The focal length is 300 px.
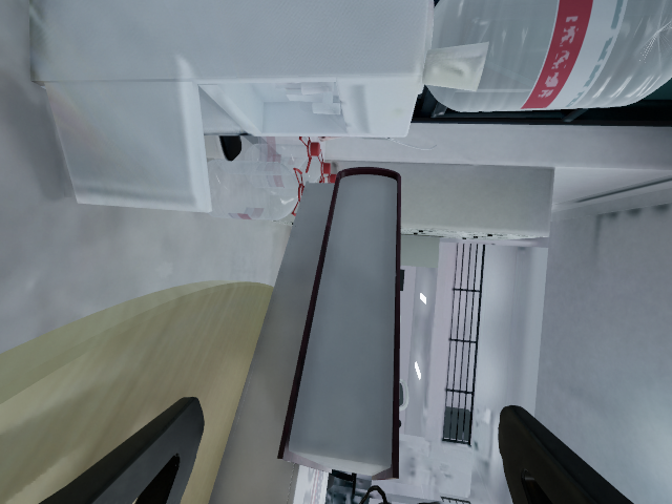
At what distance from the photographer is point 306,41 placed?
577mm

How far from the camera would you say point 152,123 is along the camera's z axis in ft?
2.16

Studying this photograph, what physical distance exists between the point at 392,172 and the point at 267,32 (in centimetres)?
57.1

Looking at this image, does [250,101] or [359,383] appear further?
[250,101]

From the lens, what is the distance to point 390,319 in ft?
0.45

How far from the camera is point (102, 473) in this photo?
64mm

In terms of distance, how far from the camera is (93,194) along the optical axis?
2.427ft

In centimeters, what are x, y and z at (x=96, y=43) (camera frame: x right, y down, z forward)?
(-50.7, -44.0, 63.3)

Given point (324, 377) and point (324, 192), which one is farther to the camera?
point (324, 192)

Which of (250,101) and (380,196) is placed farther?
(250,101)

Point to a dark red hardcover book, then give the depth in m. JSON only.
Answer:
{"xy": [366, 222], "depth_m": 0.174}

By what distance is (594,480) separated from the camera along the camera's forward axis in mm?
63

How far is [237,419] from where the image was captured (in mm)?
159

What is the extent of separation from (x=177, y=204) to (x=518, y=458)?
0.78 m

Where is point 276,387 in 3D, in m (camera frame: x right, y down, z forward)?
(-0.033, 0.076, 0.167)

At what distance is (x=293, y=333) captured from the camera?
187 mm

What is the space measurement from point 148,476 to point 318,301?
8.7 centimetres

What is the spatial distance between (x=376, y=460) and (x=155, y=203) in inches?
30.96
